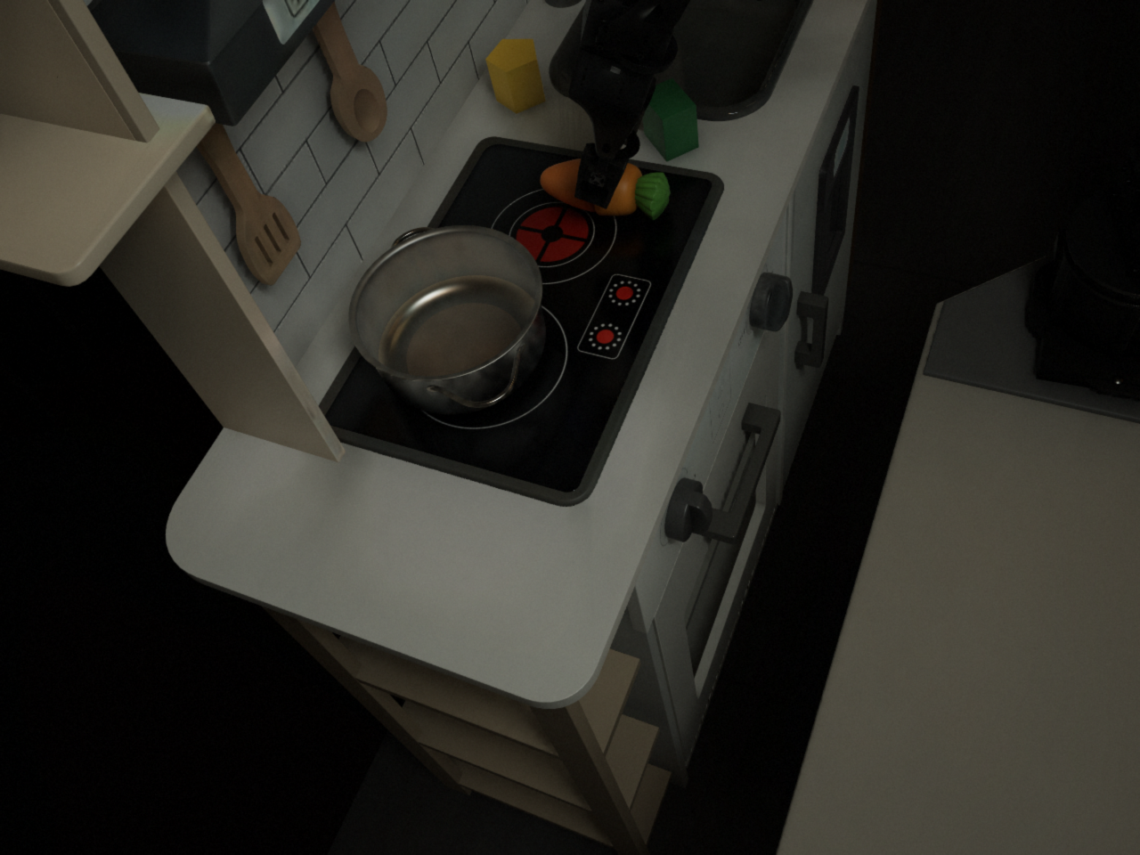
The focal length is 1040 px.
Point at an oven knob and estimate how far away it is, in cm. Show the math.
Position in the image: (775, 310)
Endpoints: (765, 330), (776, 274)
Span in the image = √((776 - 765)² + (330 - 274)²) = 57 px
True span ≈ 4.0 cm
Depth = focal length × true span / span in the image = 1040 × 4.0 / 57 = 73.0 cm
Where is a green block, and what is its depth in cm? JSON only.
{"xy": [670, 136], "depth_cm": 73.2}
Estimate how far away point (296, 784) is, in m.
1.109
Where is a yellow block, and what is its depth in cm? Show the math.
Position in the image: (508, 72)
Endpoints: (507, 39), (522, 111)
Span in the image = √((522 - 507)² + (111 - 39)²) = 74 px
True span ≈ 5.4 cm
Depth = focal length × true span / span in the image = 1040 × 5.4 / 74 = 75.9 cm
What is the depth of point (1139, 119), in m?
1.435
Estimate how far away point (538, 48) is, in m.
0.841
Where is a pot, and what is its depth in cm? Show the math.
Position in the image: (479, 337)
Endpoints: (349, 325), (543, 315)
Span in the image = √((543 - 349)² + (325 - 315)²) = 194 px
True span ≈ 11.9 cm
Depth = focal length × true span / span in the image = 1040 × 11.9 / 194 = 63.8 cm
